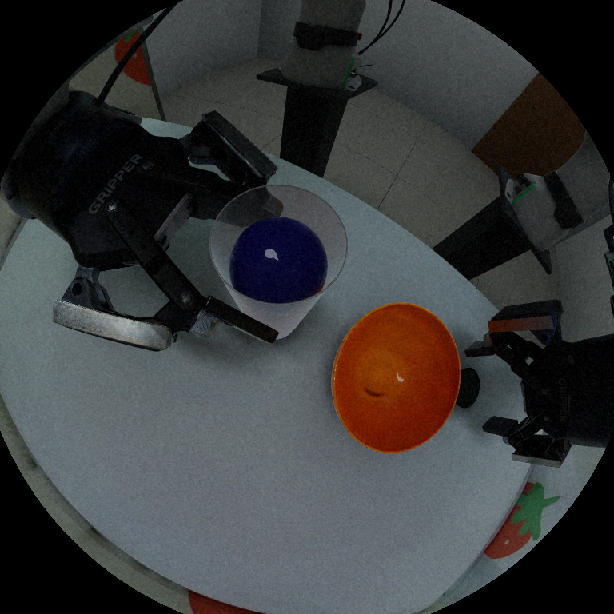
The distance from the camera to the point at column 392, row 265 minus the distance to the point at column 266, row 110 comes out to -41.1 in.
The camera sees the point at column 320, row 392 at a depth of 7.4 in.
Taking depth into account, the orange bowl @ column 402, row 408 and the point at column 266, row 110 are 77.8 in apart.
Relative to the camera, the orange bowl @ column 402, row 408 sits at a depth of 7.1 in.
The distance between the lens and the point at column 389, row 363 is 7.9 in.
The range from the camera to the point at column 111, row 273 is 7.1 in.
